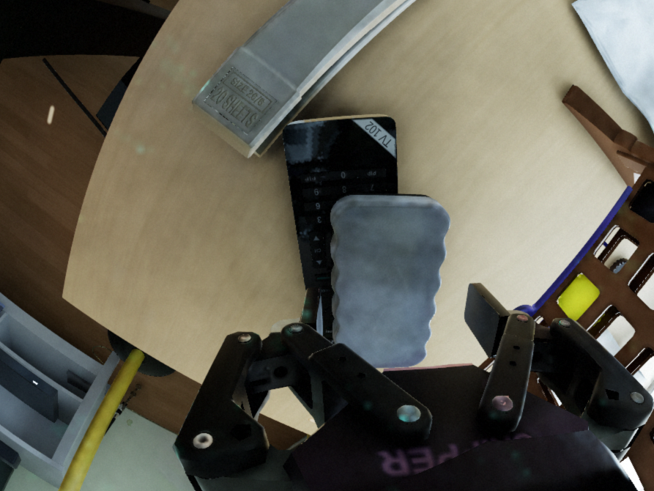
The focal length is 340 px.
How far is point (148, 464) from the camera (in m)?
1.401
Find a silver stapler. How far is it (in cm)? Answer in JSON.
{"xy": [291, 47], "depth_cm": 10.2}
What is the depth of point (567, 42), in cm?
12.9
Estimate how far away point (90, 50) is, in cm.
32.4
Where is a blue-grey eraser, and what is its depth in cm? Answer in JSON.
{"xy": [388, 300], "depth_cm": 17.5}
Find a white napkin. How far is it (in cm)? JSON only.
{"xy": [646, 79], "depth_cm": 12.4}
